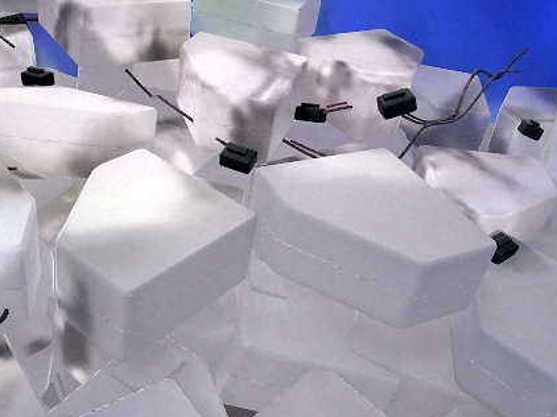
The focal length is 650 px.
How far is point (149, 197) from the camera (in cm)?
18.0
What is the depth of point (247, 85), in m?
0.225
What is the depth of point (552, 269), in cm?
20.4
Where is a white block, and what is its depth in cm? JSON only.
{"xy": [112, 25], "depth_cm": 24.6}
